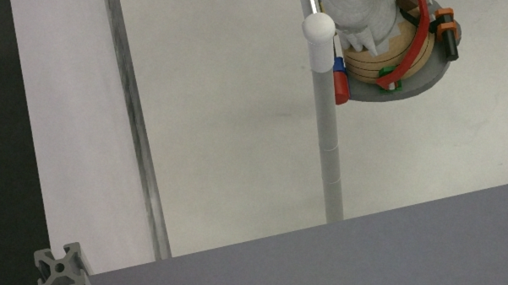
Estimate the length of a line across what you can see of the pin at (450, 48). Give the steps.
Physical size ≈ 3.6 cm
Opposite edges: (447, 30), (453, 60)
Apparent size = √((453 - 447)² + (60 - 30)²) = 31 px
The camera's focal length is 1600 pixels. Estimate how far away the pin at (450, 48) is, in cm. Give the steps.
Distance from the camera = focal length × physical size / apparent size = 1600 × 3.6 / 31 = 185.8 cm
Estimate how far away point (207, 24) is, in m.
2.16
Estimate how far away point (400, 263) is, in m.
1.10
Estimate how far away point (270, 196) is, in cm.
203.9
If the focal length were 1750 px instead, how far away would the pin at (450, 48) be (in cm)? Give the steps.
Distance from the camera = focal length × physical size / apparent size = 1750 × 3.6 / 31 = 203.2 cm
